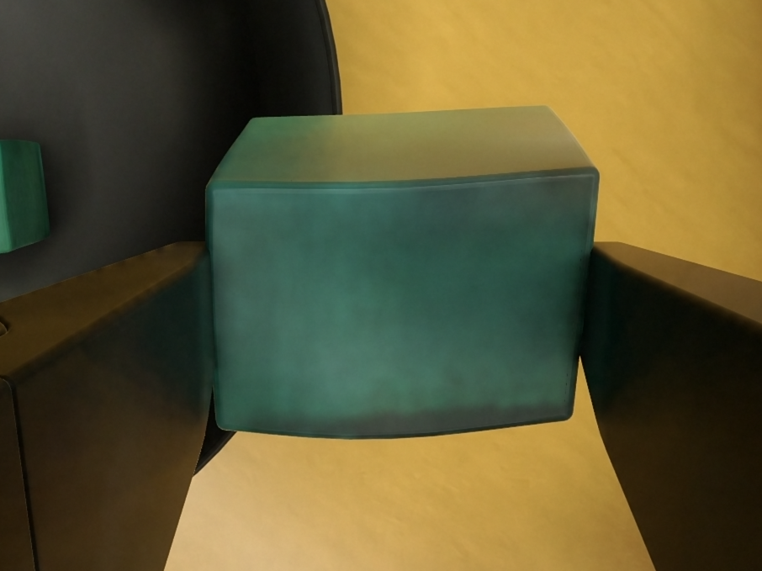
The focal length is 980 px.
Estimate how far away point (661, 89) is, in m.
0.235
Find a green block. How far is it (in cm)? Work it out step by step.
Pixel: (404, 235)
Edge pixels: (212, 283), (588, 266)
Apparent size = sqrt((588 - 212)^2 + (283 - 266)^2) = 376 px
True size: about 3.9 cm
Depth = focal length * true size / apparent size = 980 * 3.9 / 376 = 10.2 cm
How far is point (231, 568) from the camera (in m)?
0.259
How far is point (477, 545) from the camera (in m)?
0.259
